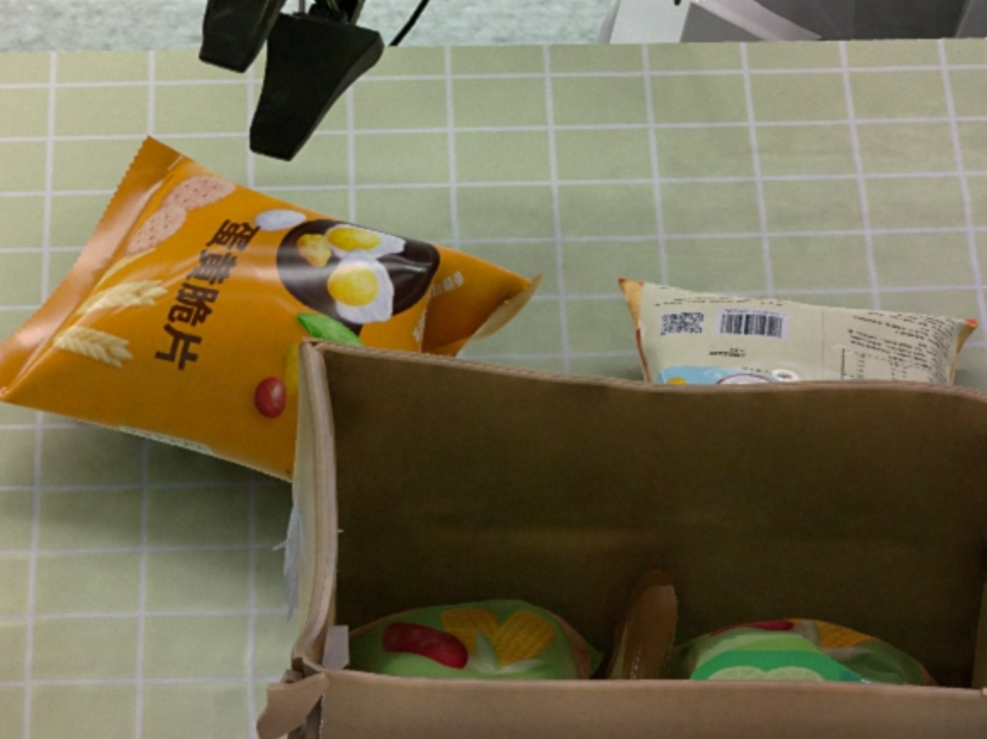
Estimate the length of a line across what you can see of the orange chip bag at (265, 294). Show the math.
Physical size: about 11.9 cm
Edge pixels: (209, 455), (297, 205)
Size in the image = sqrt((297 - 209)^2 + (455 - 205)^2) = 265 px
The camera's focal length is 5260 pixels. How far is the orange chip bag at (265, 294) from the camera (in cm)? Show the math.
Depth = focal length * physical size / size in the image = 5260 * 11.9 / 265 = 236.2 cm
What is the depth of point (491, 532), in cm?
217.9
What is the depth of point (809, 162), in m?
2.480
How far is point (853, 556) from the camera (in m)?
2.168
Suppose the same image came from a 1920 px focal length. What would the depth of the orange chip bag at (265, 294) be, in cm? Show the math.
Depth = focal length * physical size / size in the image = 1920 * 11.9 / 265 = 86.2 cm
